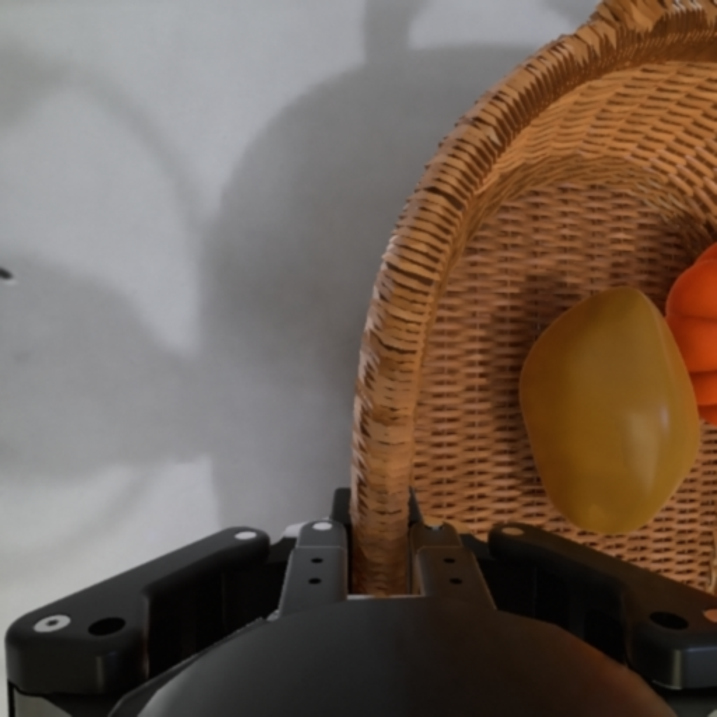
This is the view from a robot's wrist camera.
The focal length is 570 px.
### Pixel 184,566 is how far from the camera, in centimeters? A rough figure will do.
12 centimeters

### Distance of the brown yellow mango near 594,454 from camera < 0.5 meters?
Yes

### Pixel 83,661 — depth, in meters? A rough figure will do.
0.09 meters

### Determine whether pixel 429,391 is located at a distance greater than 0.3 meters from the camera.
No

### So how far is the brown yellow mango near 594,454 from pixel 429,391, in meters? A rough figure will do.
0.07 meters

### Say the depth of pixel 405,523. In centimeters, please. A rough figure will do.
14 centimeters

